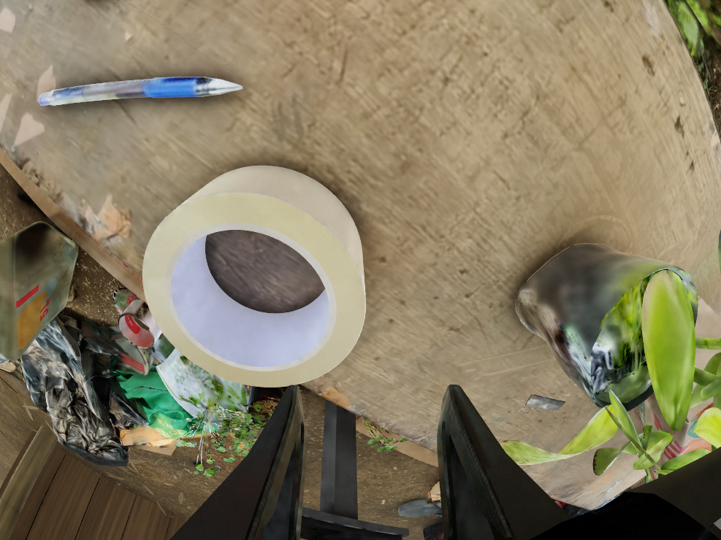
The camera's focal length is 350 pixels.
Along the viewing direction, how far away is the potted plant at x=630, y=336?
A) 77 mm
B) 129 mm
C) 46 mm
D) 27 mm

B) 129 mm

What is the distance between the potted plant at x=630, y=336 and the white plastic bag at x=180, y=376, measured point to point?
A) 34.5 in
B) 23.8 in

B) 23.8 in

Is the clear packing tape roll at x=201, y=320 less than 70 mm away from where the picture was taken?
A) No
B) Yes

A) No

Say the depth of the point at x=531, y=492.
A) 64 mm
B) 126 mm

A) 64 mm

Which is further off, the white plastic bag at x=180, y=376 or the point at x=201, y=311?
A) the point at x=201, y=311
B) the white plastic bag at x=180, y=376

B) the white plastic bag at x=180, y=376

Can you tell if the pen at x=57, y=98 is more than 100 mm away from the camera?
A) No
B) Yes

B) Yes

